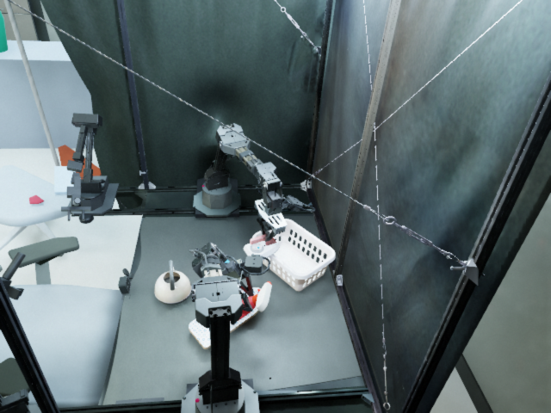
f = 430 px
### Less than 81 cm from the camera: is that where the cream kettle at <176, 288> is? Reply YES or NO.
NO

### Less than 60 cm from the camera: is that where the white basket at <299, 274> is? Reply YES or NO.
NO

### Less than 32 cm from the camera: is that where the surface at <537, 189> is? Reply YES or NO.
NO

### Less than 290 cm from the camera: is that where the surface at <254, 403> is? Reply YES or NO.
YES

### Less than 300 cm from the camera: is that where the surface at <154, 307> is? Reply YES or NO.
YES

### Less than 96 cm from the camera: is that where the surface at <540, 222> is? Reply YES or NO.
NO

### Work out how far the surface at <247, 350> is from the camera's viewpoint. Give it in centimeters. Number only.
133

